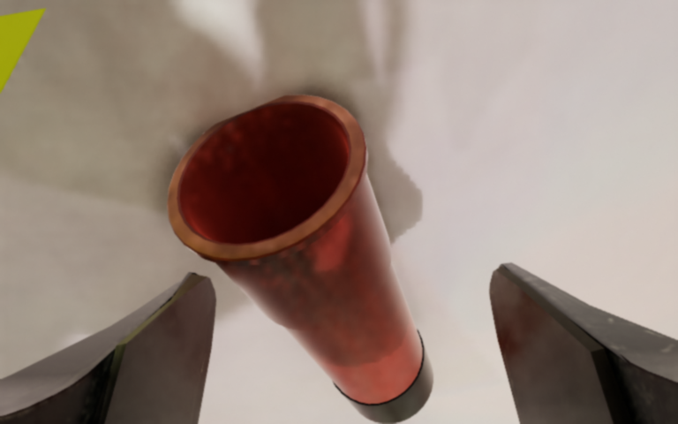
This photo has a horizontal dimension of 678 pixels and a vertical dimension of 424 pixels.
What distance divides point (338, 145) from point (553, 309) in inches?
2.38

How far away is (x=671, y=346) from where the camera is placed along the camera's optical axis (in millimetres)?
85

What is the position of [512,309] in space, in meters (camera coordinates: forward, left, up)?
(0.129, -0.039, -0.022)

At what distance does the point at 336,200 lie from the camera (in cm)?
11.2

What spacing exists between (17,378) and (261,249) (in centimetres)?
4.5

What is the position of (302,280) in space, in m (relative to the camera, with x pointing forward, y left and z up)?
(0.123, 0.008, -0.015)

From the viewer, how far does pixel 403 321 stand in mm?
170

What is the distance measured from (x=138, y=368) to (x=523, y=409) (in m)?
0.08

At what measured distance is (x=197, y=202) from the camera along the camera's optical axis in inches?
5.23

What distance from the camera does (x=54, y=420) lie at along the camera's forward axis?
0.08m

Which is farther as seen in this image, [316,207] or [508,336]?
[316,207]

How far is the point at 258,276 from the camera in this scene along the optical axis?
0.12m

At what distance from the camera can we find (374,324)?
0.15m

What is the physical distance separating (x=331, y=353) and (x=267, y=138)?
0.06 metres

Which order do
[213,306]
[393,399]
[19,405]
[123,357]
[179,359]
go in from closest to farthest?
1. [19,405]
2. [123,357]
3. [179,359]
4. [213,306]
5. [393,399]

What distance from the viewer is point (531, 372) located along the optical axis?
0.391 ft

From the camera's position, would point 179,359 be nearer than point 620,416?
No
